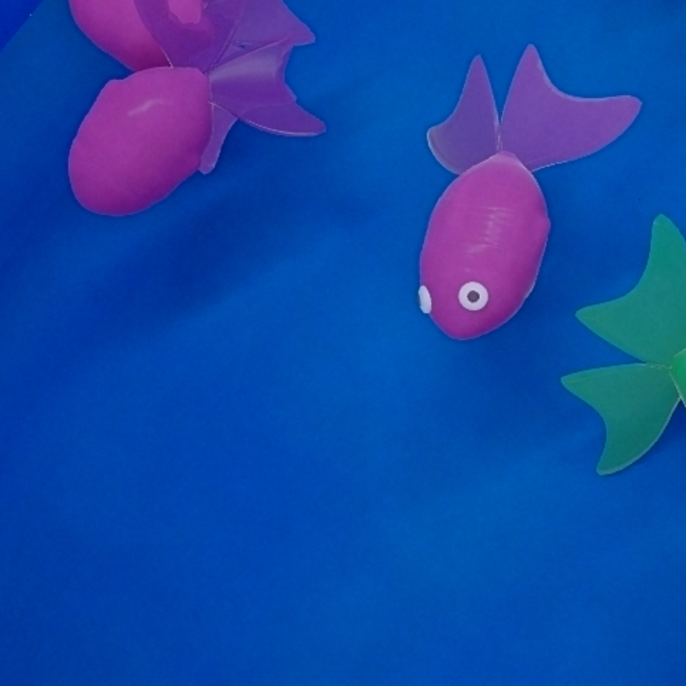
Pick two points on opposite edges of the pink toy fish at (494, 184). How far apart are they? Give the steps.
Actual size ≈ 3.4 cm
Edge pixels: (421, 307), (554, 86)
Apparent size = sqrt((554 - 421)^2 + (307 - 86)^2) = 258 px
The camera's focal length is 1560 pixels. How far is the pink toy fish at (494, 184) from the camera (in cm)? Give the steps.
Depth = focal length * actual size / apparent size = 1560 * 3.4 / 258 = 20.6 cm
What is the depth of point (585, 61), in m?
0.24
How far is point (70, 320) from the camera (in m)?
0.26
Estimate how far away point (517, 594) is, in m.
0.22
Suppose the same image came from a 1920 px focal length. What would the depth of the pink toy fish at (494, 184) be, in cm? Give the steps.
Depth = focal length * actual size / apparent size = 1920 * 3.4 / 258 = 25.3 cm
